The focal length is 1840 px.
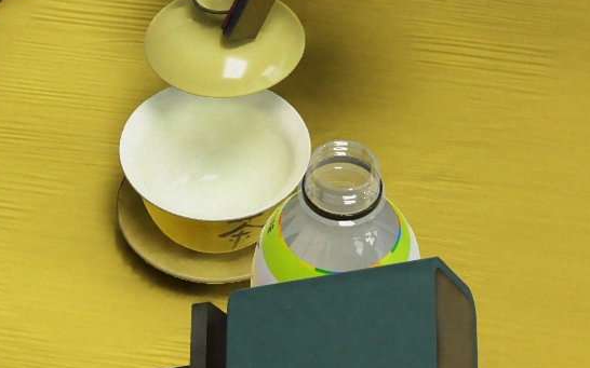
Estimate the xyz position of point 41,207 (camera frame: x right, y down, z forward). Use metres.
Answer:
(-0.126, 0.012, 0.911)

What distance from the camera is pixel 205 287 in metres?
0.881

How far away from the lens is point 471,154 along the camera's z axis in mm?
942

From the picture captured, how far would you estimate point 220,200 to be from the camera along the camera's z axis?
2.959ft

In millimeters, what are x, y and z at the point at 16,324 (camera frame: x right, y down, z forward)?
(-131, 66, 864)

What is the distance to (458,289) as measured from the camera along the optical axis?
612 millimetres

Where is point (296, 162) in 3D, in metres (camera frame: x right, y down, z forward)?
(0.001, -0.010, 0.861)

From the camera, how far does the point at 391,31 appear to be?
1.000 meters

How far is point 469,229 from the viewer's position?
91.0cm

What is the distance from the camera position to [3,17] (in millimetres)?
999

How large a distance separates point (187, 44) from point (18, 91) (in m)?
0.164

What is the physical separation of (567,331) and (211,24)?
0.222 m

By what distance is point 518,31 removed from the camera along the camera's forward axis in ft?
3.289

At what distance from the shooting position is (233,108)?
0.892 m

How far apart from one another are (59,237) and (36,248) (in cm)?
1.3

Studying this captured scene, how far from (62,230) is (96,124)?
0.237 ft
